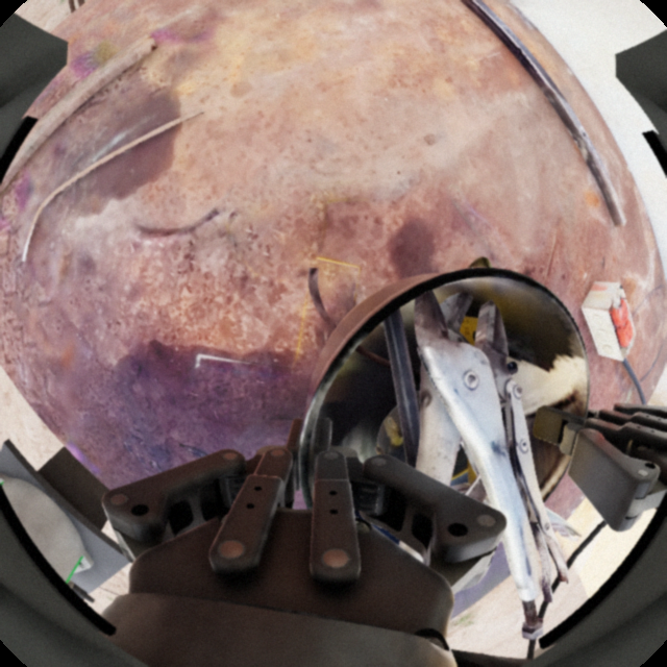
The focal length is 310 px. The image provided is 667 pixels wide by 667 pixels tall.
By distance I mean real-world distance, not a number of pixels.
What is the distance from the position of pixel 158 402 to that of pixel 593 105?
765 mm

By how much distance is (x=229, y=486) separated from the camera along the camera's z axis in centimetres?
10.5

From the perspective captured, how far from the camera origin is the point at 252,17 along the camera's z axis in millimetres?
207

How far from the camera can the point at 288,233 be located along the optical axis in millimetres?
259

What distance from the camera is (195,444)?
274 millimetres

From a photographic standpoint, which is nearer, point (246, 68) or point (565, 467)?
point (565, 467)

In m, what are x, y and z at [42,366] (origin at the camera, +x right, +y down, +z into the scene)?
(-0.312, 0.035, 0.230)

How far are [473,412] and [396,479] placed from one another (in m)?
0.063

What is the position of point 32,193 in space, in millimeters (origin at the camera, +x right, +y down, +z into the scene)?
(-322, -150, 198)

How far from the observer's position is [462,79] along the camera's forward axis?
0.259m

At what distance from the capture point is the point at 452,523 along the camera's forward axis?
7.3 centimetres

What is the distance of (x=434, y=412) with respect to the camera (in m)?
0.152

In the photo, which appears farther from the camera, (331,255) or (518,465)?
(331,255)

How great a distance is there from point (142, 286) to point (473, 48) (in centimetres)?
47.9

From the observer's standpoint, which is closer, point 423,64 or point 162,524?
point 162,524

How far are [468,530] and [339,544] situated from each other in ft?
0.120

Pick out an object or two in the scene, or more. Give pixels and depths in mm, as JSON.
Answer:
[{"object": "flat brown strip", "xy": [133, 48], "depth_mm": 180}, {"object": "thin bent rod", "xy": [25, 255], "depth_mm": 206}, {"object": "locking pliers", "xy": [477, 408], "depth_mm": 141}, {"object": "white outlet box", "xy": [613, 339], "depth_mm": 307}, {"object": "long metal bar", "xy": [564, 108], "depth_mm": 269}]

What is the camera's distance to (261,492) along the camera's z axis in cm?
8.5
